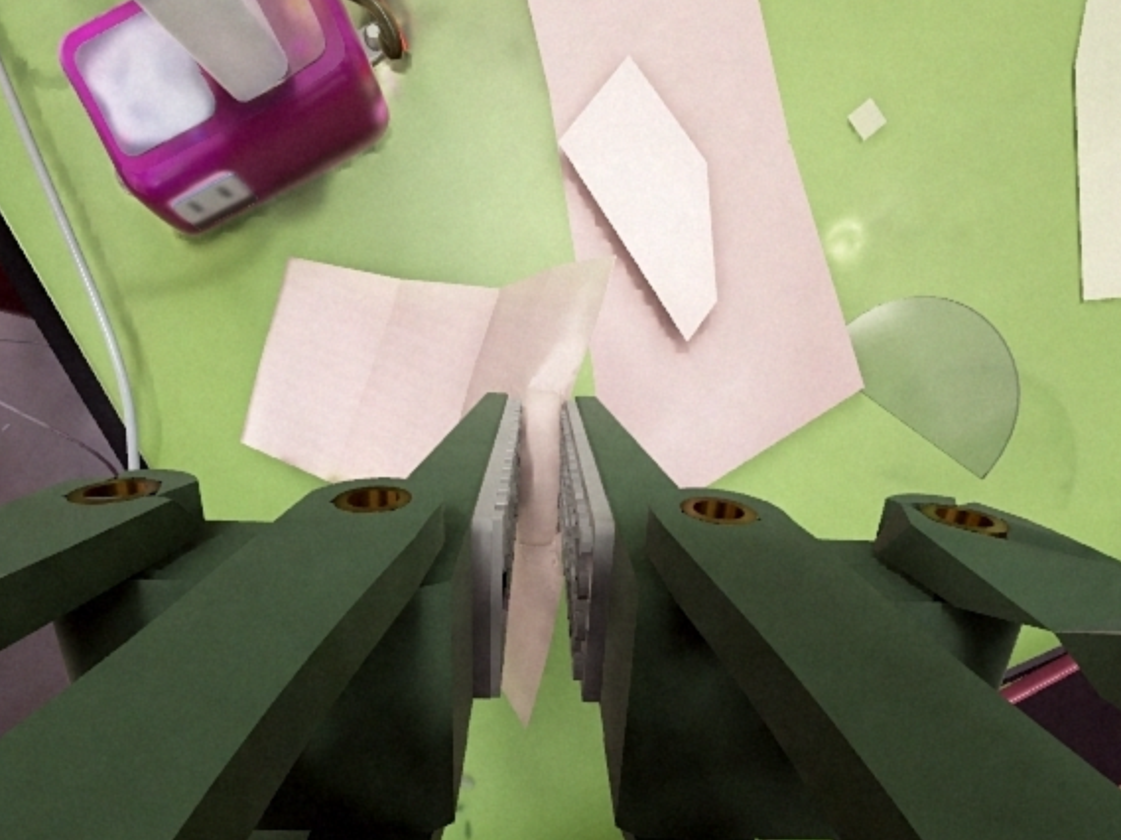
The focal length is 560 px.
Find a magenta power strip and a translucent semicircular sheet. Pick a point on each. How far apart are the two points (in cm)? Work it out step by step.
Magenta power strip: at (288, 129), depth ≈ 20.5 cm
Translucent semicircular sheet: at (948, 346), depth ≈ 24.3 cm
Gap in the image plane ≈ 27.7 cm
Depth gap = 24.3 - 20.5 = 3.8 cm
Straight-line distance = √(gap in the image plane² + depth gap²) = √(27.7² + 3.8²) = 28.0 cm
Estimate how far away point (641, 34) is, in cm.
22.4
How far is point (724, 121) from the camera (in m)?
0.23
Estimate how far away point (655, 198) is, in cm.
22.3
